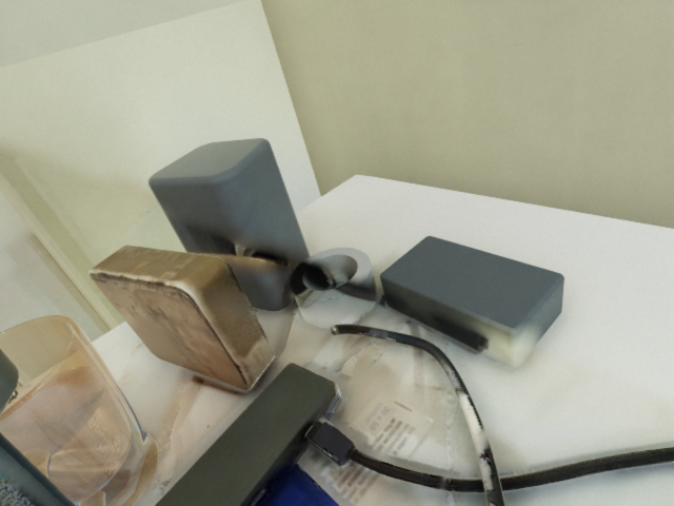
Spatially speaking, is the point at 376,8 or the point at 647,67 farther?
the point at 376,8

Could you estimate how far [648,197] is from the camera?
234 millimetres

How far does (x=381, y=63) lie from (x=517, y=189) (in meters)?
0.142

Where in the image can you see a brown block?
(212, 302)

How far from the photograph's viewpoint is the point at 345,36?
31.6cm

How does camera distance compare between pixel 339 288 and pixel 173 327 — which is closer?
pixel 173 327

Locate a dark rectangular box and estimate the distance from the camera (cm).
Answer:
(484, 312), 17.2 cm

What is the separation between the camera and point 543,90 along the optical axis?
0.786 ft

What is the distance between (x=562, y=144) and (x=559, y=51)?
0.056 m

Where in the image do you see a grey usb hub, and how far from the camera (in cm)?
(238, 472), 15.0 cm

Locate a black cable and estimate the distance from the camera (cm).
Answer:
(488, 472), 12.0 cm

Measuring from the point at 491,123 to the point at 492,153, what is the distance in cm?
2.2

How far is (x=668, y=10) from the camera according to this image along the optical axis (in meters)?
0.185

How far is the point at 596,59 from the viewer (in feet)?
0.701

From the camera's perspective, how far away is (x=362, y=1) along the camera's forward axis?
289 mm

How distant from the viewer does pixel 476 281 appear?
19.0 centimetres

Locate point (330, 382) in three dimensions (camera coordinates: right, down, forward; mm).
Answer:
(-3, 58, 176)

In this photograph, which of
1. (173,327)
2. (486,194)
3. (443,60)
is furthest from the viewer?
(486,194)

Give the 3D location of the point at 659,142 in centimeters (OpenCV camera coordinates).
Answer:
(17.8, -6.1, 21.5)

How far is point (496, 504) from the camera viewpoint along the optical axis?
11.3cm

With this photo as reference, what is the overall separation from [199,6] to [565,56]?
277 millimetres
